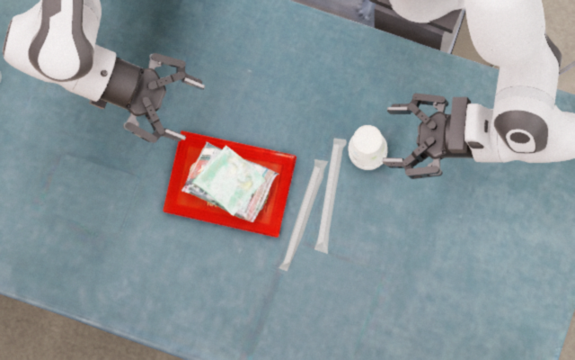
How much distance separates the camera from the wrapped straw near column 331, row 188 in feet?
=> 8.2
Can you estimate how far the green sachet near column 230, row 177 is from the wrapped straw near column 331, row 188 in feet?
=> 0.6
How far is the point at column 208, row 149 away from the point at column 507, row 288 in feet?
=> 2.0
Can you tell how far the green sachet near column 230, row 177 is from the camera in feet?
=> 8.1
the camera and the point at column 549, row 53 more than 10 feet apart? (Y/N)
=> N
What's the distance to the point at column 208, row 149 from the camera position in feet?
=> 8.1
